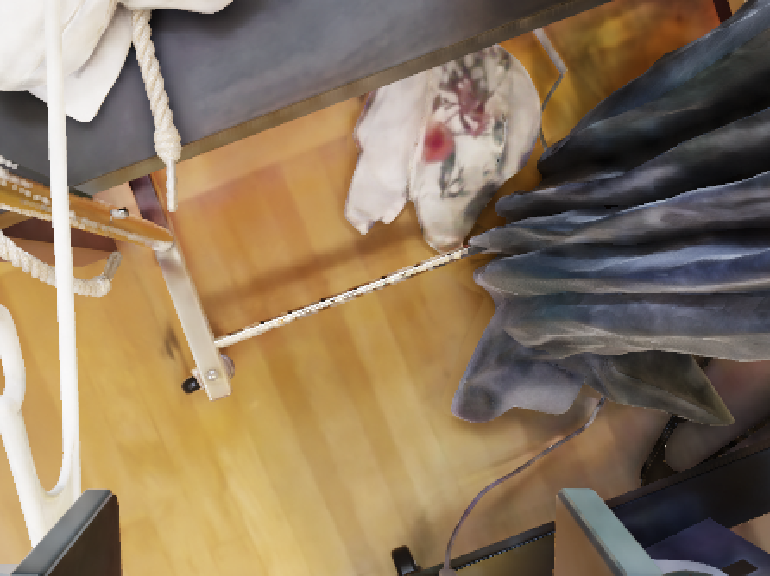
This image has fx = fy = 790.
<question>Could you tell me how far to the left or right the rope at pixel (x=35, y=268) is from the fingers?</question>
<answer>left: 20.1 centimeters</answer>
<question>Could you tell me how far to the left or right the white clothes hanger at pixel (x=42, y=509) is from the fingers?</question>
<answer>left: 10.8 centimeters</answer>
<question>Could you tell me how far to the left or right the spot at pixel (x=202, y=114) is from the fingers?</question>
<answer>left: 8.5 centimeters</answer>
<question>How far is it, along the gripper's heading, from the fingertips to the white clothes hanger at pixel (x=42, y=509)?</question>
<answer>about 11.9 centimeters</answer>
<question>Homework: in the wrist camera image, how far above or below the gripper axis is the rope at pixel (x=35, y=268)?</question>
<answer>up: 1.0 centimeters</answer>
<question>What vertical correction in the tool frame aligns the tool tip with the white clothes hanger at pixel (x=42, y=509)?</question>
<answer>down: 5.2 centimeters</answer>
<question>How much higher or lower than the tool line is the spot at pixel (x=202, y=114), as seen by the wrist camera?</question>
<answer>up: 11.3 centimeters</answer>
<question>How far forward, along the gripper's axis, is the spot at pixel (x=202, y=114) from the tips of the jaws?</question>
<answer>about 38.1 centimeters</answer>
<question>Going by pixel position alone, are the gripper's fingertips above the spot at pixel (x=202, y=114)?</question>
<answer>no</answer>
